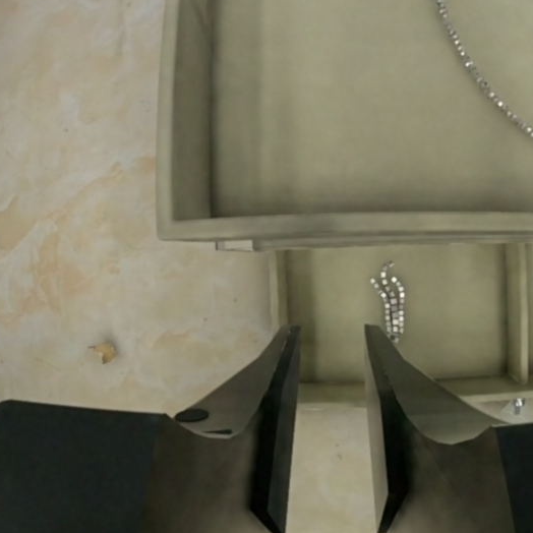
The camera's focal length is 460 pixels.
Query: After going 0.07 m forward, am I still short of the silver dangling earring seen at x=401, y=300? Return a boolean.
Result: false
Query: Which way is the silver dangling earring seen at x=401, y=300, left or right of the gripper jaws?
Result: right
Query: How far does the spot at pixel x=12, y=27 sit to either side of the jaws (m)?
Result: left: 0.204 m
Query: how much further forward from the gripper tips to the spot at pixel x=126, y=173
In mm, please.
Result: 98 mm
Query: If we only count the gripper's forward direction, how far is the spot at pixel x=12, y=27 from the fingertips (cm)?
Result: 18.1 cm
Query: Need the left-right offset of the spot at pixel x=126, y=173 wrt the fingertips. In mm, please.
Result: left: 105 mm
